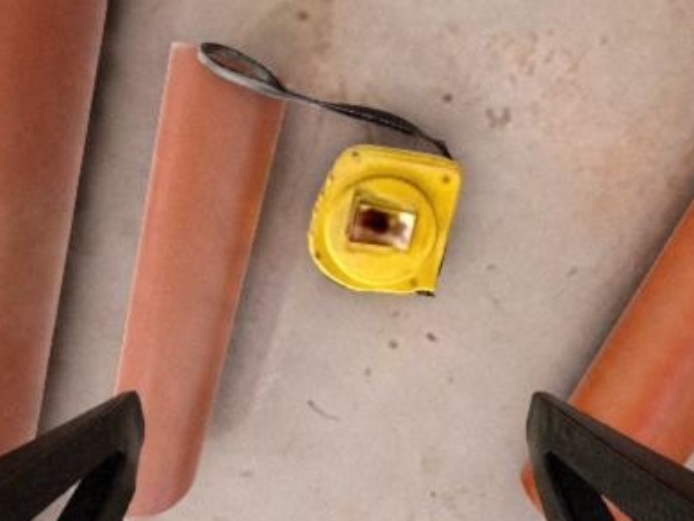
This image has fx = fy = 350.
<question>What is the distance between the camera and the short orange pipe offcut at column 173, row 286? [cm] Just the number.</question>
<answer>17.2</answer>
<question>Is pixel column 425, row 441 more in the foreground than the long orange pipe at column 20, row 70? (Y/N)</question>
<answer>N</answer>
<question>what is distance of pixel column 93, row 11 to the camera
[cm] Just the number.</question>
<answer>15.6</answer>
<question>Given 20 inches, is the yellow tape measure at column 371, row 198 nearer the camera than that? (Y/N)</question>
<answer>Y</answer>
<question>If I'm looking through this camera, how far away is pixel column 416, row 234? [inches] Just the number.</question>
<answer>7.2</answer>
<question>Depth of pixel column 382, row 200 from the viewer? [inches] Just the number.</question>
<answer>7.0</answer>
